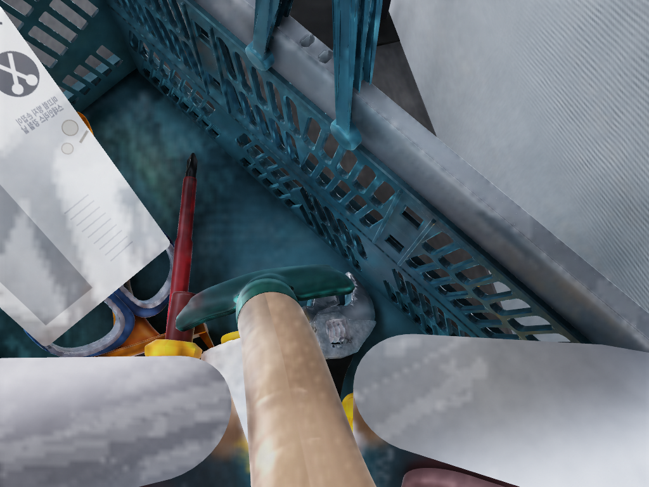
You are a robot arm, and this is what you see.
the trowel at (x=314, y=437) depth (from camera) (centimetres): 7
real distance pixel (x=120, y=316) to the trowel at (x=314, y=437) (centimetres): 20
pixel (x=493, y=344) depth from viewpoint (centimetres): 9
farther from camera (pixel (x=582, y=273) vs pixel (x=548, y=367)): pixel (x=582, y=273)
pixel (x=493, y=344) / pixel (x=180, y=119) distance (centimetres): 27
pixel (x=109, y=254) depth from viewpoint (centimetres): 24
pixel (x=414, y=162) camera range (centimetres): 16
direct distance pixel (x=548, y=367)–pixel (x=109, y=254) (centimetres): 21
